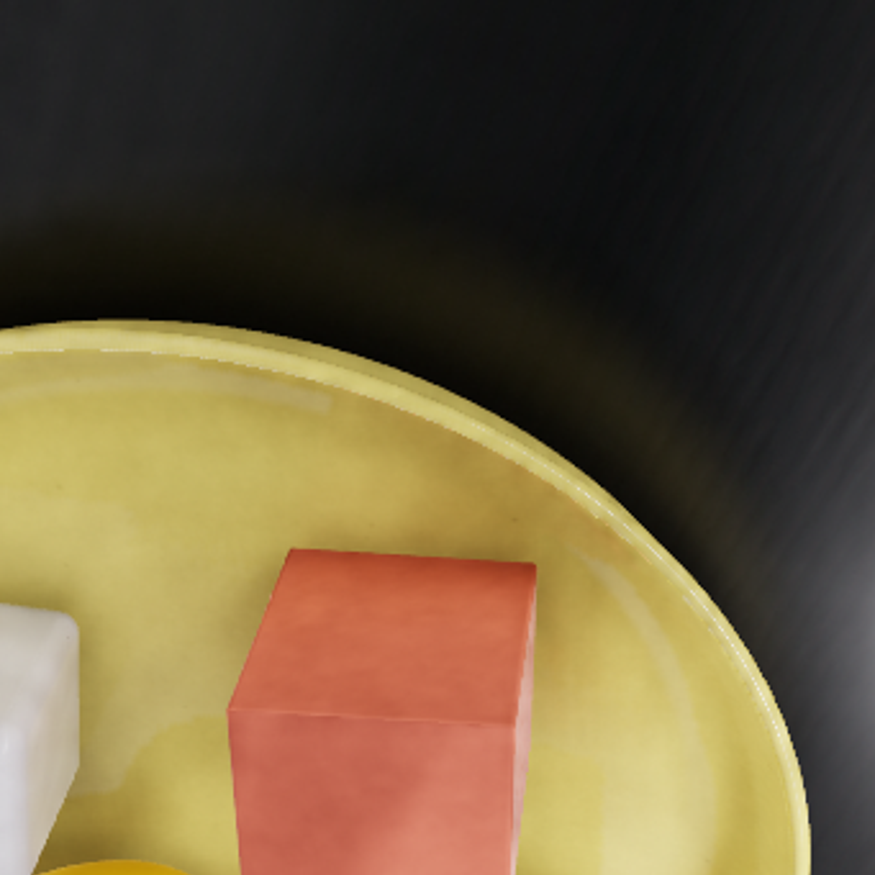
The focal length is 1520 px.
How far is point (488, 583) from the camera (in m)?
0.212
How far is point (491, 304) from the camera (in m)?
0.204
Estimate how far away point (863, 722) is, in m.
0.242
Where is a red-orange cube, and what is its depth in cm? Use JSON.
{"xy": [327, 717], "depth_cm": 18.6}
